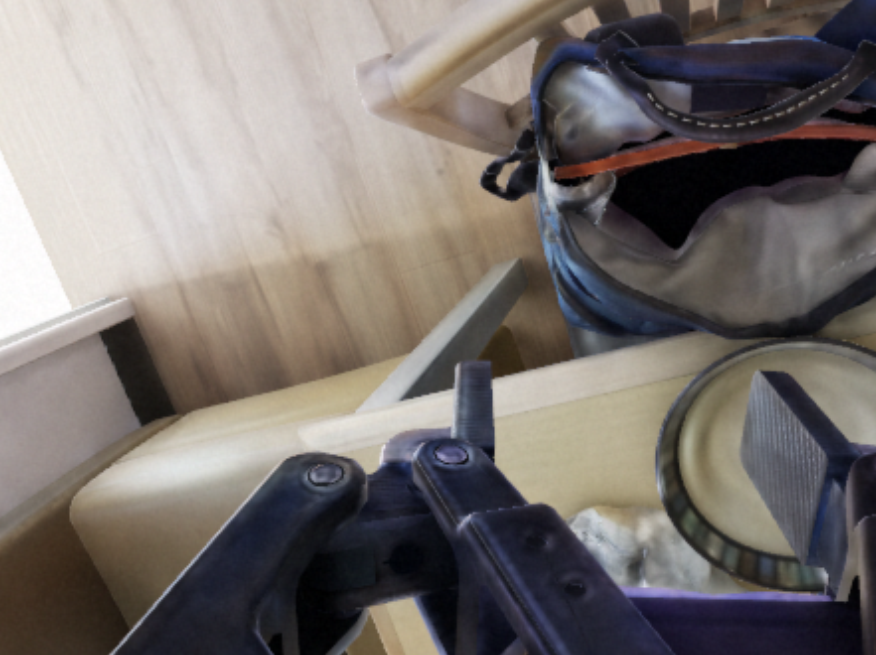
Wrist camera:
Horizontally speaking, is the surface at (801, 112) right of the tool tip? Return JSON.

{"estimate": true}

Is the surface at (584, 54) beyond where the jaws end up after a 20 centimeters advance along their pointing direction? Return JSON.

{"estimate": true}

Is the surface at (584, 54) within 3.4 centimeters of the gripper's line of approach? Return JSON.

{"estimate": false}

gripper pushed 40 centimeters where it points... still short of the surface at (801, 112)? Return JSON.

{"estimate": false}

